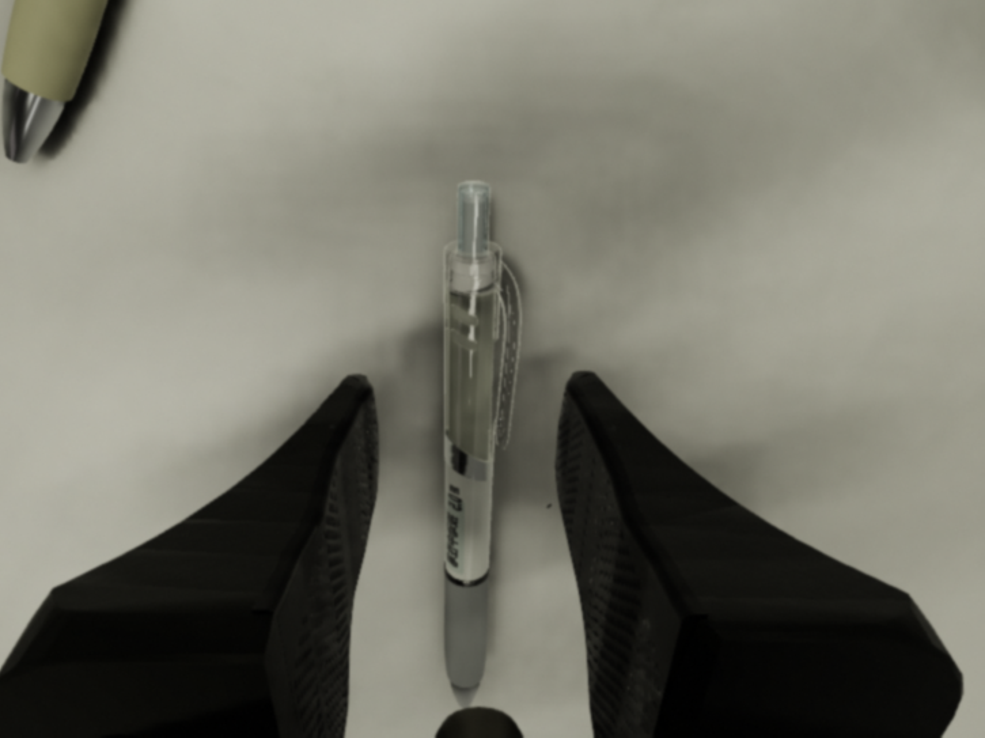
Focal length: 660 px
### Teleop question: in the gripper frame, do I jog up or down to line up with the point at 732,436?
down

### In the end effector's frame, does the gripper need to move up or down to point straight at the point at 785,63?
up

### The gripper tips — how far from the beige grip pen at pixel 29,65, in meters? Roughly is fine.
0.09

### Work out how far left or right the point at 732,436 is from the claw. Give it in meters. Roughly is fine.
0.06 right

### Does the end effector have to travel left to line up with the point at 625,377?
No.

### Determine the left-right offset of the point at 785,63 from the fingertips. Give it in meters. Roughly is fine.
0.05 right

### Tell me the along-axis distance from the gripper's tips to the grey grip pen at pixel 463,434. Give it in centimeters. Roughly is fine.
1

